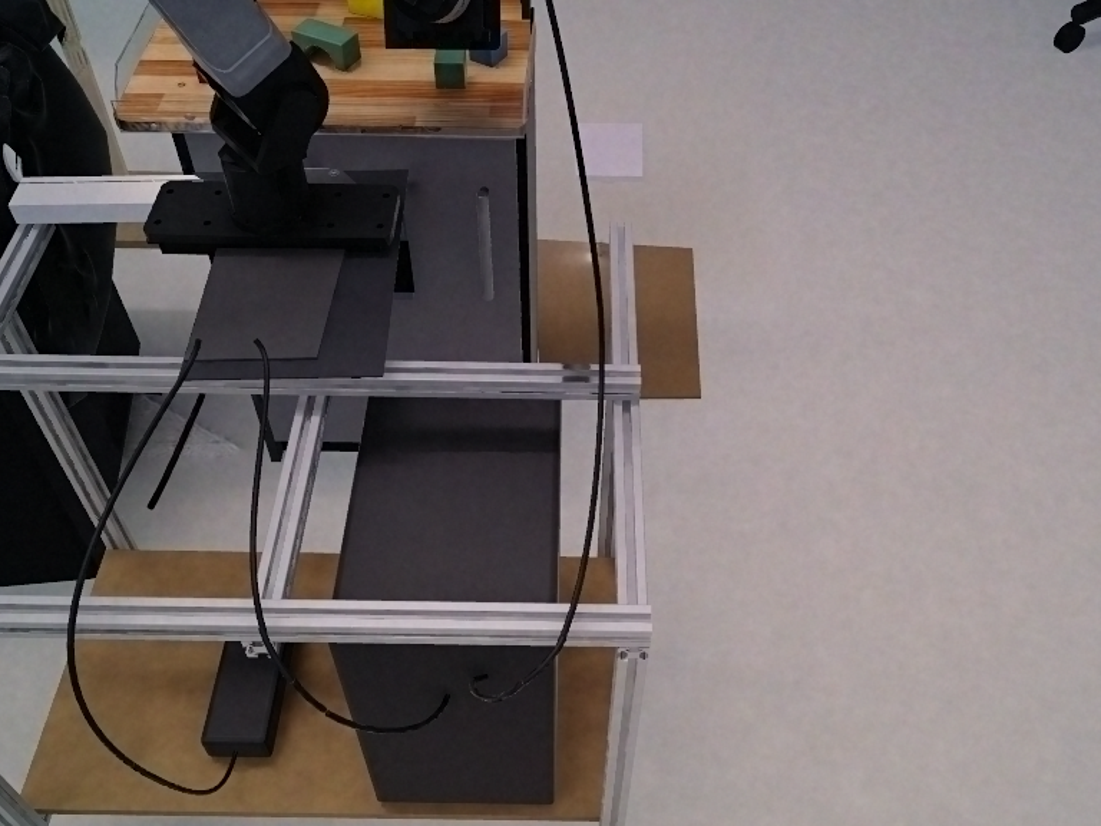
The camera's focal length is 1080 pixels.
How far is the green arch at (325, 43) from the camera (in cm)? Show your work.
Real size ≈ 7.0 cm
Endpoints: (291, 34), (360, 54)
Apparent size = √((360 − 291)² + (54 − 34)²) = 72 px
Depth = focal length × real size ÷ apparent size = 1080 × 7.0 ÷ 72 = 105.0 cm
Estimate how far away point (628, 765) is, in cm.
82.6
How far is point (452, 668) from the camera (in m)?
0.775
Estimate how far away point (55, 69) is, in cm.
124.7
